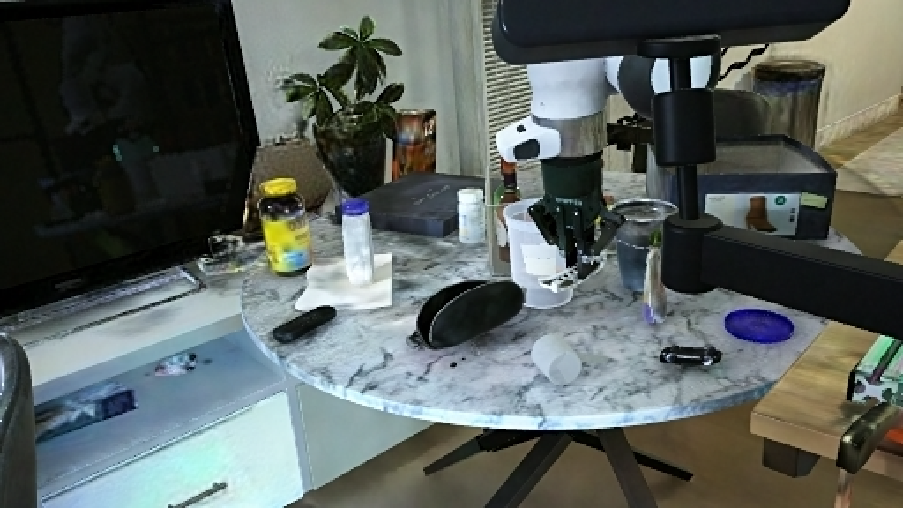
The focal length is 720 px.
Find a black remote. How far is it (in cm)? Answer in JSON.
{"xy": [311, 320], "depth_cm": 104.9}
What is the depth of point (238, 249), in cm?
165.6
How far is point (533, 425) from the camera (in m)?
0.81
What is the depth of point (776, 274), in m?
0.32
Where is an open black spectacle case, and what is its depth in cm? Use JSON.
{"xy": [468, 320], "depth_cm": 92.4}
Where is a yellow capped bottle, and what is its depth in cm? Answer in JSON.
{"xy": [288, 261], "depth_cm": 123.2}
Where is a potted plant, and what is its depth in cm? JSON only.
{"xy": [350, 129], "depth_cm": 172.4}
